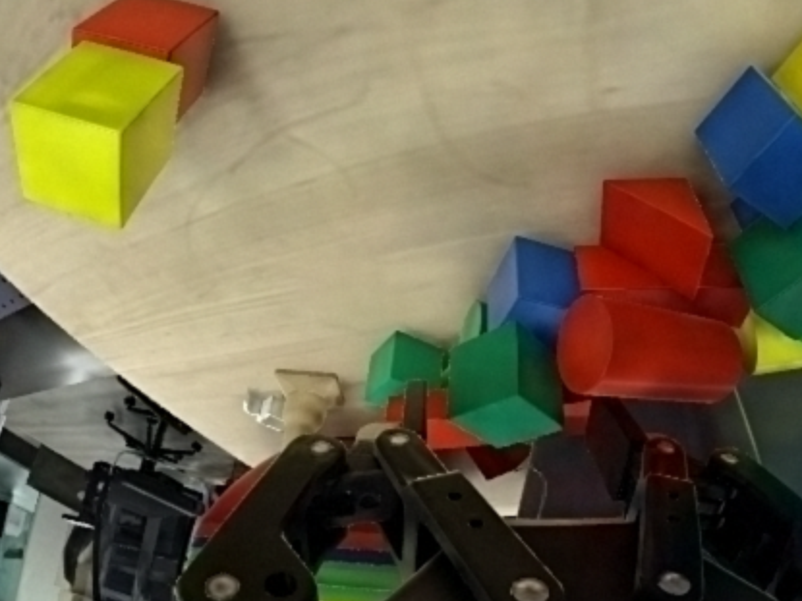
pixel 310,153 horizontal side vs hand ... Left.
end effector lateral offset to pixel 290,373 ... Left by 10 centimeters.
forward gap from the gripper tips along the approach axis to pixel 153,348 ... 8 centimeters.
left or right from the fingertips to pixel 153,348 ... Left.
